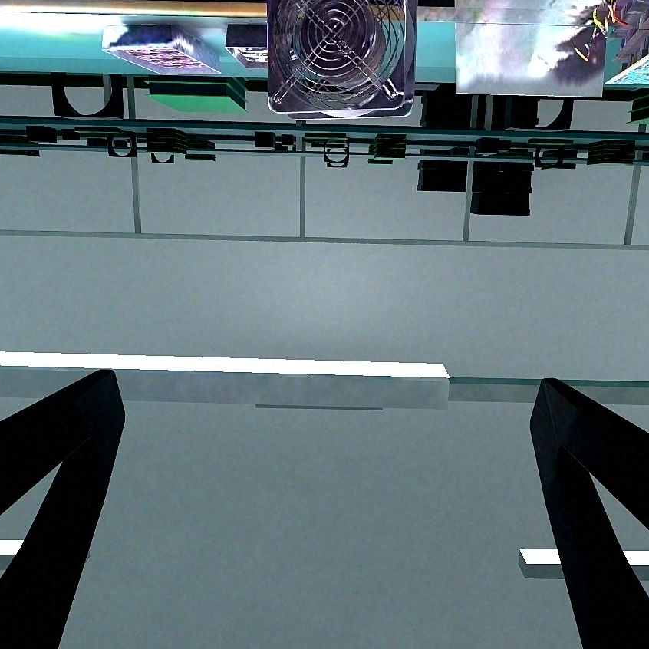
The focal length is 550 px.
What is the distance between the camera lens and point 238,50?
0.91 metres

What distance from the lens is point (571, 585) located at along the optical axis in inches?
4.03

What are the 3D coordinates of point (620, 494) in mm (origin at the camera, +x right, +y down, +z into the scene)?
(46, 26, 85)

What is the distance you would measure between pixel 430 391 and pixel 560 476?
787 millimetres

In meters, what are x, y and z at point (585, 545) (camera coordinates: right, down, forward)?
(0.047, 0.040, 0.099)

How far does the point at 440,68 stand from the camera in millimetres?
1098

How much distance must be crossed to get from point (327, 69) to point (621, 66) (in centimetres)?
37.1

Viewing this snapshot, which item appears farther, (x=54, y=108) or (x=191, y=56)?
(x=54, y=108)

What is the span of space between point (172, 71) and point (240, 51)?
0.703 ft

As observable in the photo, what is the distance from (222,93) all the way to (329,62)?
2.383ft

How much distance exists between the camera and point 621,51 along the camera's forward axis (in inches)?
30.10

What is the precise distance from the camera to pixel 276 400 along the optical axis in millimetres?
896

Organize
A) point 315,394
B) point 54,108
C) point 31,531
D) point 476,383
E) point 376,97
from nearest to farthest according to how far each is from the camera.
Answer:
1. point 31,531
2. point 376,97
3. point 315,394
4. point 476,383
5. point 54,108

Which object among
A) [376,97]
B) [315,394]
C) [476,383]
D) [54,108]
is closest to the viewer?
[376,97]

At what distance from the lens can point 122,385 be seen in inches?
35.51

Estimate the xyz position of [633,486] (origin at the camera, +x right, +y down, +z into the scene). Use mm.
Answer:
(46, 24, 82)

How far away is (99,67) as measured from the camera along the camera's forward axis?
1198 mm

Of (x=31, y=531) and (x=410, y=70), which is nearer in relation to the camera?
(x=31, y=531)

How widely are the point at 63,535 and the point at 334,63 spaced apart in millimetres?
677

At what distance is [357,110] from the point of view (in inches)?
26.54

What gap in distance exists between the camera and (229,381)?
892 mm

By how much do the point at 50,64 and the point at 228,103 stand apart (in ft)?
1.36

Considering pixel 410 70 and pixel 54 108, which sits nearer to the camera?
pixel 410 70
